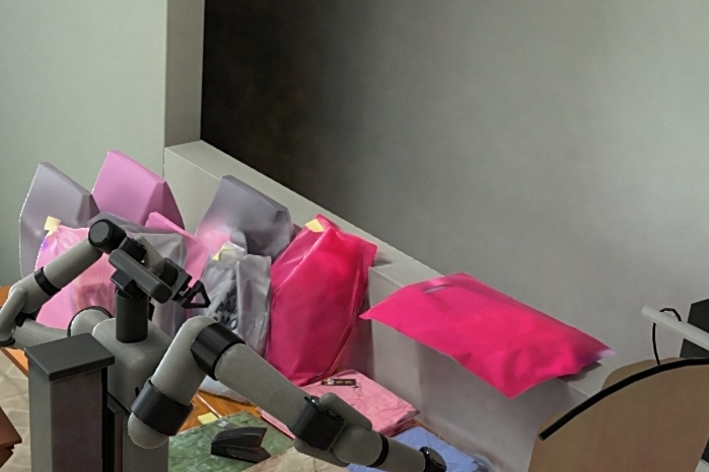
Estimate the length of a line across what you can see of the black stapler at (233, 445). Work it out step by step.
Actual span ≈ 11.8 cm
Endpoints: (210, 445), (261, 445)
Span in the image = 261 − 210 = 51 px
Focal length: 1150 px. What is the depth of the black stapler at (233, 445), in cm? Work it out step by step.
Depth = focal length × actual span ÷ span in the image = 1150 × 11.8 ÷ 51 = 266.1 cm
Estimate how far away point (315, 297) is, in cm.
282.3
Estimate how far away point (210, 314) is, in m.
2.87
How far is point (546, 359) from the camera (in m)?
2.46
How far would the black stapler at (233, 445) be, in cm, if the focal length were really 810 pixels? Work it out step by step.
Depth = focal length × actual span ÷ span in the image = 810 × 11.8 ÷ 51 = 187.4 cm
